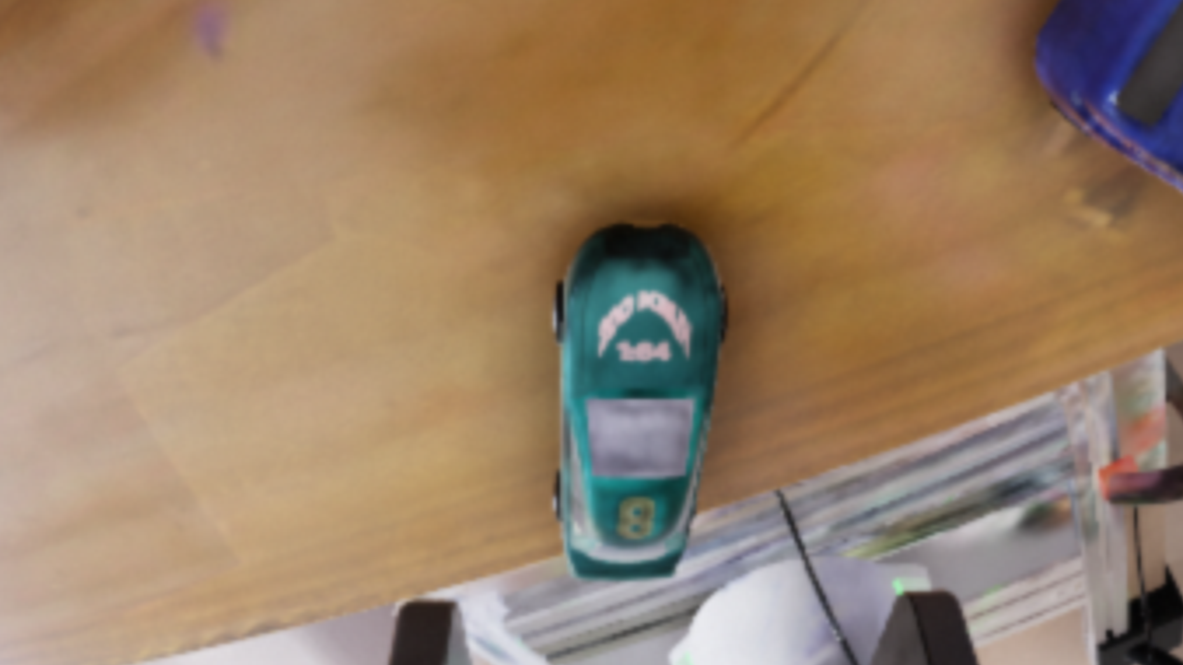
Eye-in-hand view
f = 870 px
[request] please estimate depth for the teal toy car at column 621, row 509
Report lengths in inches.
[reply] Approx. 5.3in
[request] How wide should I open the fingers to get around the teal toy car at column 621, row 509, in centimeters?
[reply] Approx. 2.3cm
